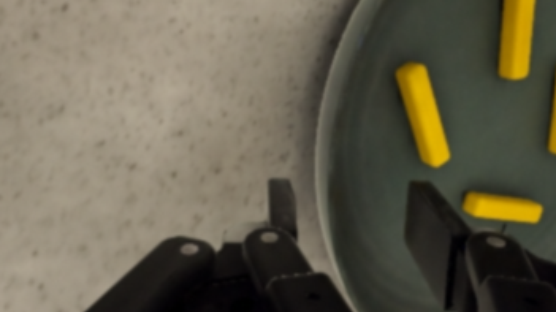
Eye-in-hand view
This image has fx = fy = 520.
Q1. how much do we shift the wrist sideways to center the fingers on the yellow stick at column 430, row 143
(in meters)
A1. right: 0.051

Q2. how much do we shift the wrist sideways to center the fingers on the point at column 263, row 182
(in meters)
A2. left: 0.026

Q3. how much do we shift the wrist sideways to center the fingers on the point at column 449, row 3
(in meters)
A3. right: 0.060

Q4. What is the depth gap between the gripper fingertips and the yellow stick at column 430, row 143, along the approach direction only in meters? Number only.
A4. 0.074

